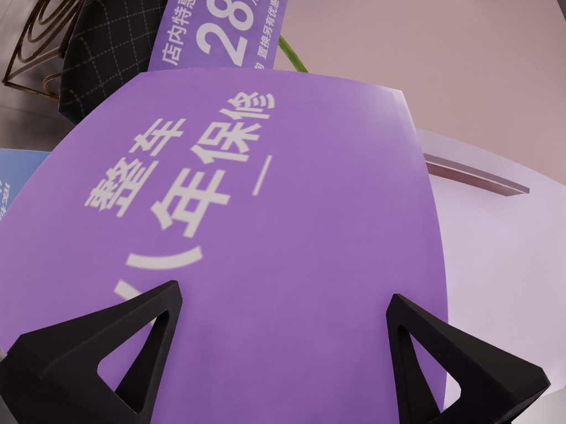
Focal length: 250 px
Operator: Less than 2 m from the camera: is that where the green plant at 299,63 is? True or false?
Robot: true
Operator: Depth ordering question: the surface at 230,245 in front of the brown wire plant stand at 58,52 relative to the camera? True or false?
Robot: true
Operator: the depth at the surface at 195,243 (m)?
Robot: It's 0.139 m away.
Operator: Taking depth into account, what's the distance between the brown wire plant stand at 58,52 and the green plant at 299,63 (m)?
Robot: It's about 0.722 m.
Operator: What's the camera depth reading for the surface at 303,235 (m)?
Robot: Around 0.143 m.
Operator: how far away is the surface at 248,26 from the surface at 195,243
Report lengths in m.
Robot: About 0.660 m.
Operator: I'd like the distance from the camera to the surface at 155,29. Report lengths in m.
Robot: 0.394 m from the camera.
